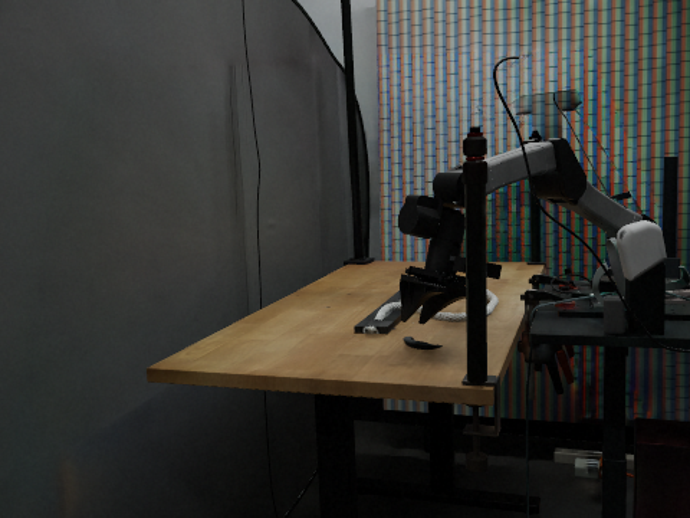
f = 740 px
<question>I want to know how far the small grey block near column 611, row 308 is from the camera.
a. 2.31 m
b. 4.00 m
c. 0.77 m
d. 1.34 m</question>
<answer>d.</answer>
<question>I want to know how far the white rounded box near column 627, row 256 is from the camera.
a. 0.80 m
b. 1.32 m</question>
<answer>b.</answer>
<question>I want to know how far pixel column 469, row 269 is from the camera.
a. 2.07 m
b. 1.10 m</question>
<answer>b.</answer>
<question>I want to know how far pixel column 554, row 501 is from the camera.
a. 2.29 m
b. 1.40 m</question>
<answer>a.</answer>
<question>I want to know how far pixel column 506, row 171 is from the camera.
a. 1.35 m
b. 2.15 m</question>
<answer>a.</answer>
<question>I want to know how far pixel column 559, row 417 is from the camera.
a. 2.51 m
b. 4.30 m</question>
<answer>a.</answer>
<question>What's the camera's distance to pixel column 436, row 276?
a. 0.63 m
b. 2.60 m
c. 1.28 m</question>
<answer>c.</answer>
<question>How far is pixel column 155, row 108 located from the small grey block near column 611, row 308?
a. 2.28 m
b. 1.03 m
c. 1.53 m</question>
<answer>b.</answer>
